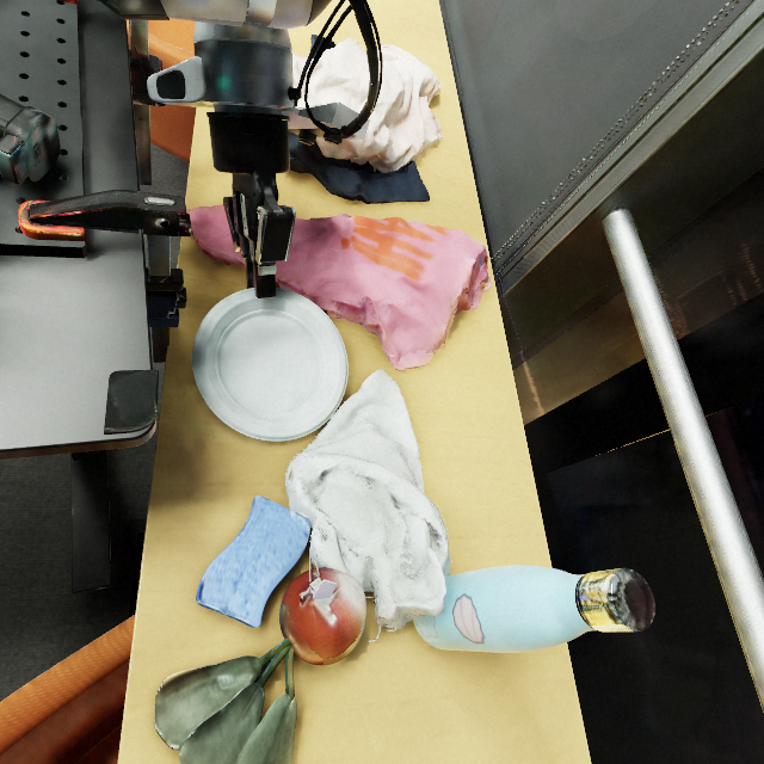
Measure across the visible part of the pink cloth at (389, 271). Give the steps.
Physical size ≈ 22.6 cm
Opposite edges: (312, 217), (454, 317)
Size in the image = √((454 - 312)² + (317 - 217)²) = 174 px
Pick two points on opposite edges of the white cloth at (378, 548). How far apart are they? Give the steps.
Physical size ≈ 22.9 cm
Opposite edges: (334, 414), (404, 626)
Size in the image = √((404 - 334)² + (626 - 414)²) = 223 px
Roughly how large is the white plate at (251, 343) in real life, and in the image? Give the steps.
Physical size ≈ 17.2 cm
Opposite edges: (213, 306), (326, 420)
Size in the image = √((326 - 213)² + (420 - 306)²) = 161 px
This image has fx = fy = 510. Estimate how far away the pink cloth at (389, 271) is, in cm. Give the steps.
Distance from the camera = focal length × physical size / size in the image = 510 × 22.6 / 174 = 66.2 cm
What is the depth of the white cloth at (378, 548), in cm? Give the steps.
Distance from the camera = focal length × physical size / size in the image = 510 × 22.9 / 223 = 52.4 cm
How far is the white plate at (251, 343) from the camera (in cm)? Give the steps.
Distance from the camera = focal length × physical size / size in the image = 510 × 17.2 / 161 = 54.5 cm
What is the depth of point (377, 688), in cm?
48.6
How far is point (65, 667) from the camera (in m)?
0.472
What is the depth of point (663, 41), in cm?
60.7
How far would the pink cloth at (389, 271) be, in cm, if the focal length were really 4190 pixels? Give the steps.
Distance from the camera = focal length × physical size / size in the image = 4190 × 22.6 / 174 = 544.2 cm
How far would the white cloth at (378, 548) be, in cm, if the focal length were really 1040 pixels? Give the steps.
Distance from the camera = focal length × physical size / size in the image = 1040 × 22.9 / 223 = 106.8 cm
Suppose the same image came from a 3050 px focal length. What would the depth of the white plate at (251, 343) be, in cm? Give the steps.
Distance from the camera = focal length × physical size / size in the image = 3050 × 17.2 / 161 = 325.8 cm
